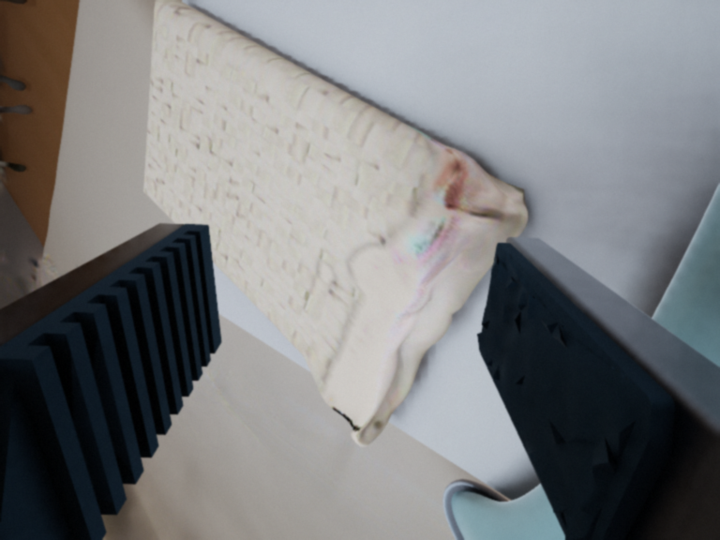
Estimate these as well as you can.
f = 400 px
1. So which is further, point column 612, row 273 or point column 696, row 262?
Point column 612, row 273
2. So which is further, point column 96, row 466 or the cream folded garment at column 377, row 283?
The cream folded garment at column 377, row 283
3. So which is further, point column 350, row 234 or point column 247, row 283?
Point column 247, row 283
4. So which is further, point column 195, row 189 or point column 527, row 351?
Point column 195, row 189
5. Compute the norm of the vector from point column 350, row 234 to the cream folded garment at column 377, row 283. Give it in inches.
1.0 inches
